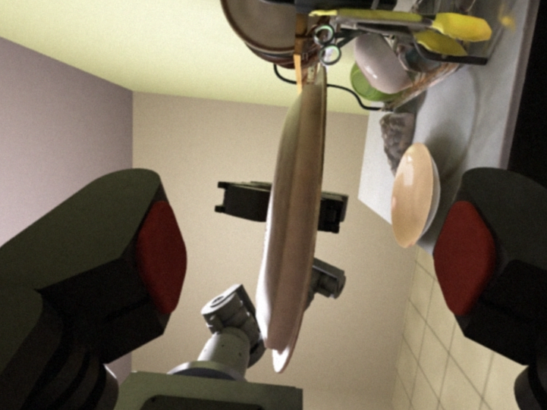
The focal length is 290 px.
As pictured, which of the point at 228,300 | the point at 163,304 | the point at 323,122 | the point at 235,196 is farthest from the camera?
the point at 228,300

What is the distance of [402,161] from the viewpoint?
28.52 inches

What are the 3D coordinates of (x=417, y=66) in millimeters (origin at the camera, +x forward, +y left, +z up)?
(570, -297, 285)

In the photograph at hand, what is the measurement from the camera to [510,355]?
83 millimetres

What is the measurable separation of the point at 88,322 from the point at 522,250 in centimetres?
11.6

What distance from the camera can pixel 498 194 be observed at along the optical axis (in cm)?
8.8

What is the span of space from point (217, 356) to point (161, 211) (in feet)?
1.650

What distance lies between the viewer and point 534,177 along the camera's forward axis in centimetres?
38.0

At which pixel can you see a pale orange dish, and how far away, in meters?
(410, 212), 0.714 meters

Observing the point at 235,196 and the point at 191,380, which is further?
the point at 191,380

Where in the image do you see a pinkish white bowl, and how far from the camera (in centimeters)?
(396,79), 60.0 centimeters

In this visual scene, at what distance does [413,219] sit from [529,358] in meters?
0.677

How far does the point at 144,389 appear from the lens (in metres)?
0.393

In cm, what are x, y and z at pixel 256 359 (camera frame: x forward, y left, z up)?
(64.2, 3.5, -33.9)

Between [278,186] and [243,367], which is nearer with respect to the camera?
[278,186]

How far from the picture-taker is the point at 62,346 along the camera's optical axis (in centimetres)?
7.3

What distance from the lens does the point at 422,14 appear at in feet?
1.687

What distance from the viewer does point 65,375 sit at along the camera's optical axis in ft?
0.228

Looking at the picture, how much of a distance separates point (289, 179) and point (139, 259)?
0.342 ft
